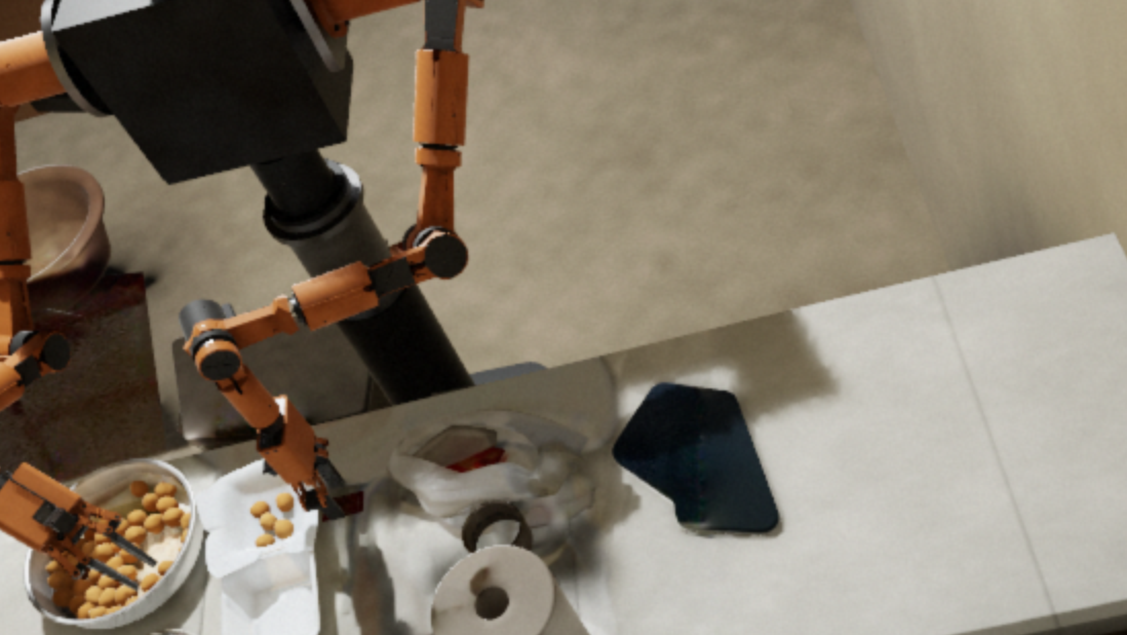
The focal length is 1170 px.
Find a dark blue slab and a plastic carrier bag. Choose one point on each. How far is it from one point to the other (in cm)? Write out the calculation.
Dark blue slab: at (664, 432), depth ≈ 162.4 cm
Plastic carrier bag: at (456, 438), depth ≈ 168.2 cm
Offset across the image ≈ 29.5 cm
Depth offset = 168.2 - 162.4 = 5.8 cm
Straight-line distance = √(offset across the image² + depth offset²) = √(29.5² + 5.8²) = 30.1 cm
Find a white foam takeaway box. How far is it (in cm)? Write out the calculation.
Location: (290, 611)
Edges: (221, 606), (318, 606)
Size in pixels = 318 - 221 = 97 px
Actual size ≈ 12.8 cm
Distance from the camera = focal length × actual size / size in pixels = 1170 × 12.8 / 97 = 154.4 cm
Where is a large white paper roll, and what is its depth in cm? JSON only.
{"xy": [520, 619], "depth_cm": 127.9}
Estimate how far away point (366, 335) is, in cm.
200.5
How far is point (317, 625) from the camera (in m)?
1.543
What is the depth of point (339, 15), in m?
1.537
